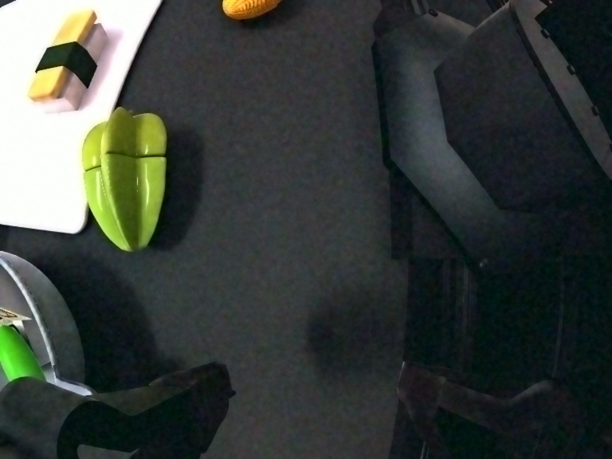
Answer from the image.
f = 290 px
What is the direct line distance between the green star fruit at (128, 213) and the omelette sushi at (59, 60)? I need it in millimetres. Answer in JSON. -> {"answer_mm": 128}
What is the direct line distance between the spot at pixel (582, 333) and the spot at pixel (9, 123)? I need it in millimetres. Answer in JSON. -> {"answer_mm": 564}
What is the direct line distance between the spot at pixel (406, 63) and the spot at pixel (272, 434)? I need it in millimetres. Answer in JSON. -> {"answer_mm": 248}
